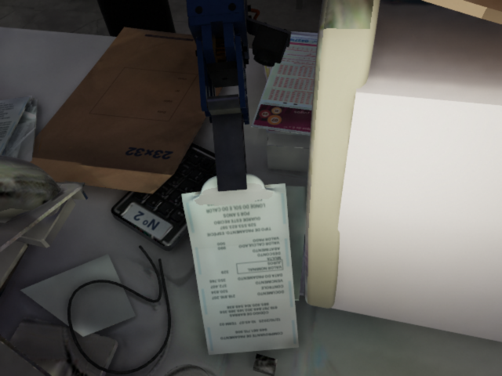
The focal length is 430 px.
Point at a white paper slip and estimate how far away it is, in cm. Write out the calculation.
Pixel: (229, 284)
Edge pixels: (194, 267), (290, 259)
Size in pixels = √((290 − 194)² + (267 − 259)²) = 96 px
Physical size ≈ 8.1 cm
Distance = focal length × physical size / size in pixels = 430 × 8.1 / 96 = 36.3 cm
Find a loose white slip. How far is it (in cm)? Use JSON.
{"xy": [90, 305], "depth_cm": 44.4}
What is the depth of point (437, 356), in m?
0.397
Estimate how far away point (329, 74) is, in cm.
20.9
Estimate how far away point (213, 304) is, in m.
0.373
